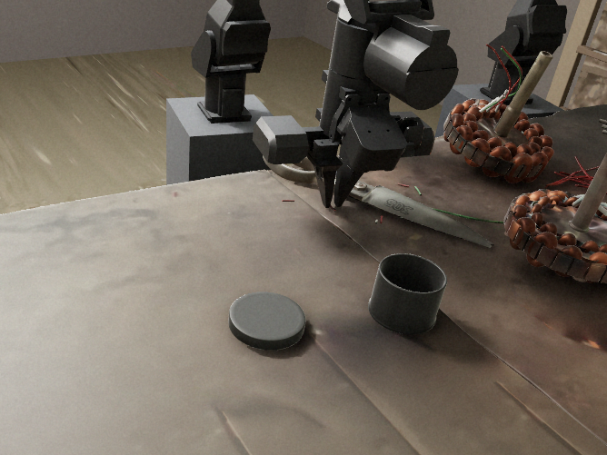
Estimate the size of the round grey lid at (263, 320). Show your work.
Actual size ≈ 6.3 cm
Opposite edges: (229, 315), (305, 326)
Size in the image = √((305 − 229)² + (326 − 315)²) = 77 px
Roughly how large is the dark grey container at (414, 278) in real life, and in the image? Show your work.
Actual size ≈ 5.6 cm
Opposite edges: (374, 284), (440, 303)
Size in the image = √((440 − 374)² + (303 − 284)²) = 69 px
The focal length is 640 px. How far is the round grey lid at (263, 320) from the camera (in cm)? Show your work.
Depth = focal length × actual size ÷ size in the image = 640 × 6.3 ÷ 77 = 52.4 cm
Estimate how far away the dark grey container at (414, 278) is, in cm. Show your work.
Depth = focal length × actual size ÷ size in the image = 640 × 5.6 ÷ 69 = 51.9 cm
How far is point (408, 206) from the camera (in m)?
0.716
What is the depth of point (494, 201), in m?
0.764
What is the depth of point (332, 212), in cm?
71.1
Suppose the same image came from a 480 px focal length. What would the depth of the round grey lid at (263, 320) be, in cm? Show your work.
Depth = focal length × actual size ÷ size in the image = 480 × 6.3 ÷ 77 = 39.3 cm
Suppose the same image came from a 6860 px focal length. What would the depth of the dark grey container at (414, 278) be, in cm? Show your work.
Depth = focal length × actual size ÷ size in the image = 6860 × 5.6 ÷ 69 = 556.8 cm
